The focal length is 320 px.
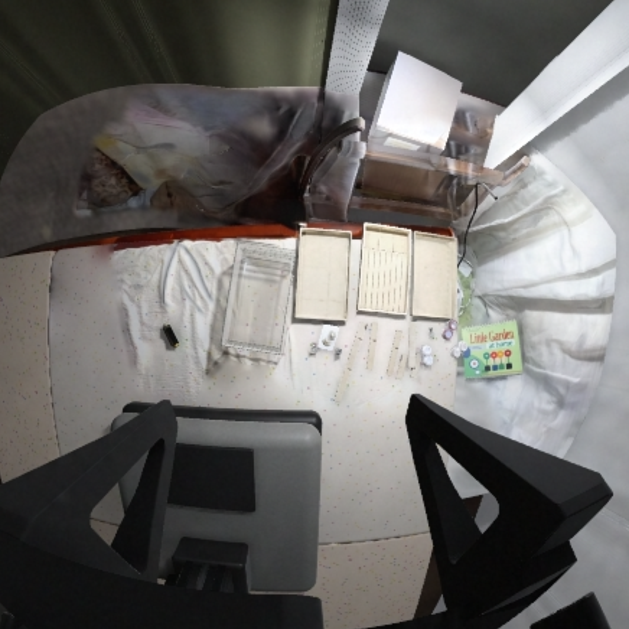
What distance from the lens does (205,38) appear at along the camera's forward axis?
1.239ft

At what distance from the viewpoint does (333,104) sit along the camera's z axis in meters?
0.536

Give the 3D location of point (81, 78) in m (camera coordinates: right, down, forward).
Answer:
(-0.568, -0.590, 0.486)

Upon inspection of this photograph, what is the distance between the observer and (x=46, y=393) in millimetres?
724

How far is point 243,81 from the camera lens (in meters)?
0.494

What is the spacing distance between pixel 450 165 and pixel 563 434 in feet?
2.374

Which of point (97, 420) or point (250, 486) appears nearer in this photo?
point (250, 486)

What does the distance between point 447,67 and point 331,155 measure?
0.914 m

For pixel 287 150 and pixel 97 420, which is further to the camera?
pixel 97 420

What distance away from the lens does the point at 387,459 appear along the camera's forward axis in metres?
0.795

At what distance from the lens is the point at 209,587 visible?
42.0cm

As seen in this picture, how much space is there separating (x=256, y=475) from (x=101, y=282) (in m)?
0.655

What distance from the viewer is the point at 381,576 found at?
78.2cm

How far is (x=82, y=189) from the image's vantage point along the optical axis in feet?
3.474

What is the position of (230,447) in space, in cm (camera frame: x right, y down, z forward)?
(-16.4, 26.0, 57.2)

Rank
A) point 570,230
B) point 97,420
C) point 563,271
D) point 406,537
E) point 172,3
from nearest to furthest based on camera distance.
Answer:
point 172,3, point 570,230, point 563,271, point 97,420, point 406,537

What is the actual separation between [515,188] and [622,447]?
0.664 meters
